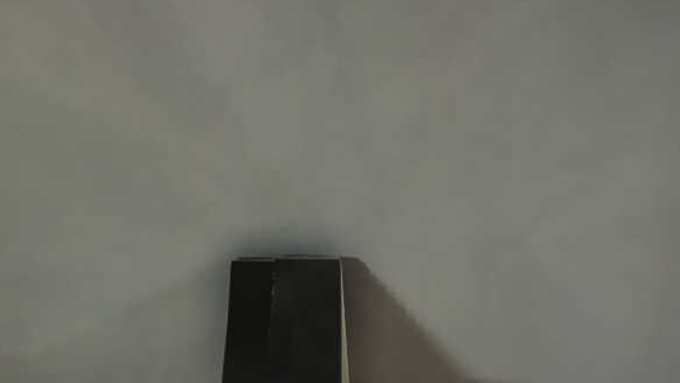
1. Is the spot at (x=426, y=368) less than 9 inches away from where the picture was taken? Return a boolean.
true
2. Looking at this photo, what's the depth of the spot at (x=330, y=6)? [inches] A rough figure will do.
around 5 inches
3. If I'm looking through this camera, how far away is the spot at (x=461, y=95)? [inches] A rough figure will do.
around 5 inches
4. I'm wondering how far the spot at (x=257, y=30) is from the spot at (x=461, y=95). [inches] A rough figure will do.
around 1 inch
5. Estimate the true distance between the spot at (x=644, y=53) and the spot at (x=94, y=109). [inches] A rough figure will do.
around 2 inches
6. How far is the spot at (x=94, y=109) from where the picture was taken? [inches] A rough figure will do.
around 5 inches
7. What distance separates the spot at (x=400, y=204) from the camera? [inches] A rough figure will do.
around 6 inches
8. Is the camera more than 4 inches away from the spot at (x=644, y=53)? Return a boolean.
true
